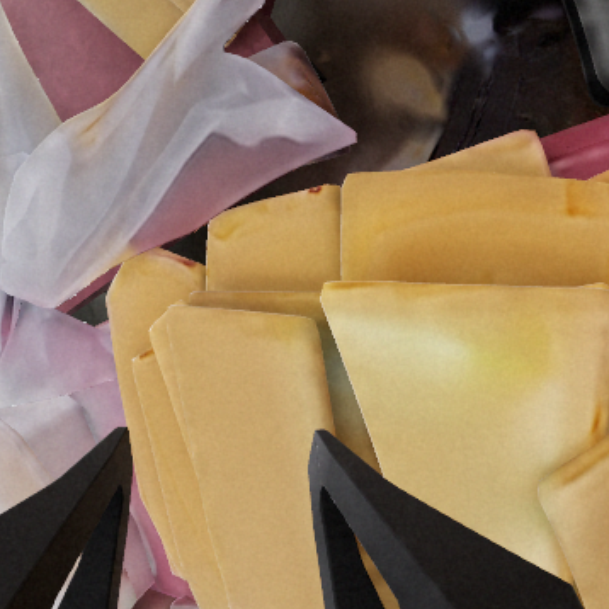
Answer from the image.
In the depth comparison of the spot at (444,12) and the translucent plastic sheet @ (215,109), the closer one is the translucent plastic sheet @ (215,109).
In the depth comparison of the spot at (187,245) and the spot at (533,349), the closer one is the spot at (533,349).
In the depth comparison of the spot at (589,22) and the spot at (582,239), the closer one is the spot at (582,239).
